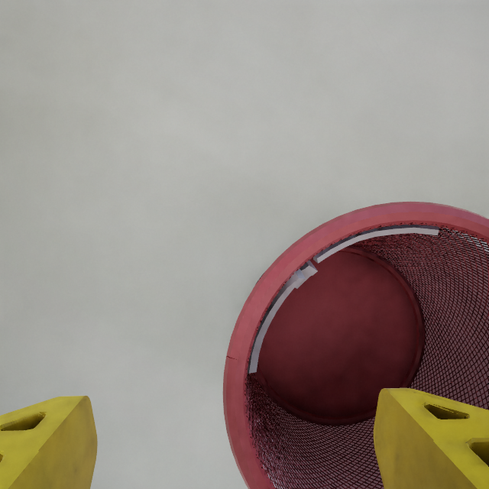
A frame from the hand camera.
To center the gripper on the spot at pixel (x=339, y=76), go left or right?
right
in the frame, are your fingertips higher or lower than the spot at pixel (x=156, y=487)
higher
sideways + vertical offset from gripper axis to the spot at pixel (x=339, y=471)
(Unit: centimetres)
right 3.5 and down 7.3
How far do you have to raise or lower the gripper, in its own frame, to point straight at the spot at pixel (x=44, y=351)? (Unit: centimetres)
down 6.8
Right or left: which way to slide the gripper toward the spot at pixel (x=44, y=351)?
left
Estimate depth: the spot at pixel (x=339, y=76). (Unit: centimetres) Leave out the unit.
22.3
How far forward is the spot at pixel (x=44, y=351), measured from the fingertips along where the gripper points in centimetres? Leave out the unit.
10.5
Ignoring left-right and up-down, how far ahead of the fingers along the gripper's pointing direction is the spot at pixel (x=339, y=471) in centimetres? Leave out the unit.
4.5
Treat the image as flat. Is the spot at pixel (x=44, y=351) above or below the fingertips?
above
